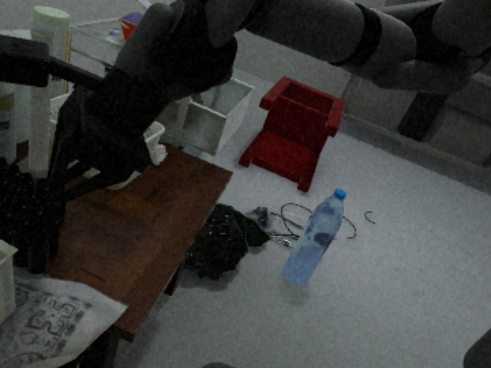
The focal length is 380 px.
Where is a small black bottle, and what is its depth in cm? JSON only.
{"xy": [41, 252], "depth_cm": 40.4}
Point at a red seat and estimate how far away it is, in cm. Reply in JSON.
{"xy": [289, 132], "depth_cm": 176.1}
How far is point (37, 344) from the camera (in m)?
0.364
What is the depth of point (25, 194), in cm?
46.0
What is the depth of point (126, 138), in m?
0.337
